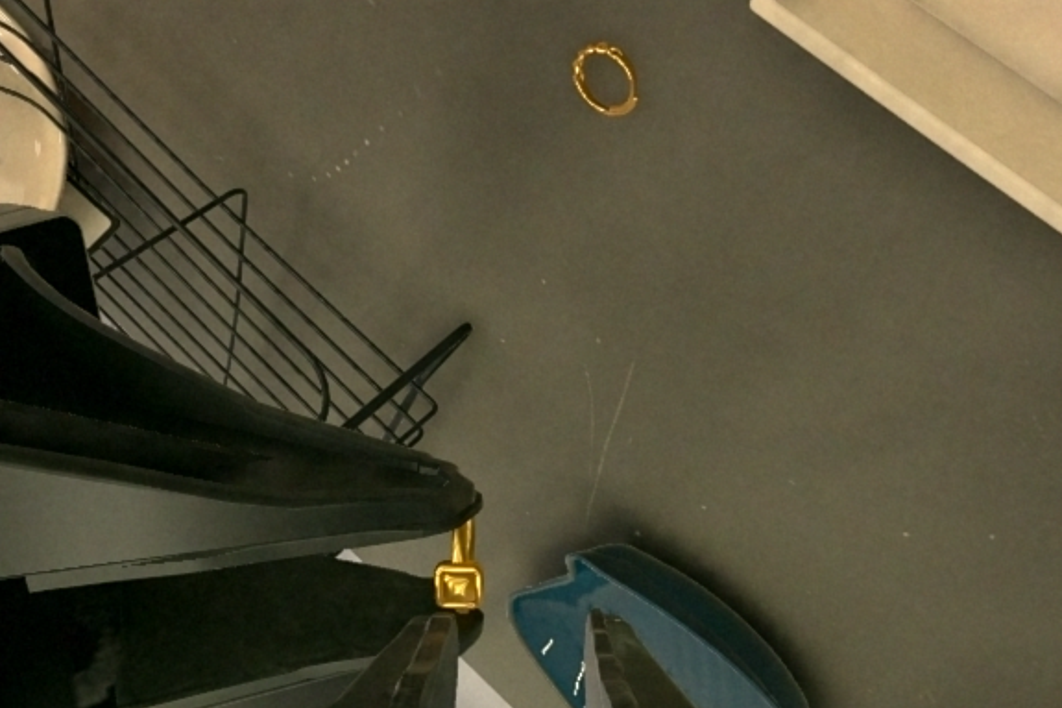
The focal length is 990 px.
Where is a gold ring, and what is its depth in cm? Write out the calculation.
Pixel: (582, 85)
Opposite edges: (589, 44), (624, 114)
Size in the image = √((624 - 589)² + (114 - 44)²) = 78 px
Physical size ≈ 2.1 cm
Depth = focal length × physical size / size in the image = 990 × 2.1 / 78 = 26.7 cm
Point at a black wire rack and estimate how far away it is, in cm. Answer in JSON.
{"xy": [464, 331], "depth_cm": 39.2}
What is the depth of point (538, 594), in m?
0.482
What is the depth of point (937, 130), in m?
0.187
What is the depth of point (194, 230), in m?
0.517
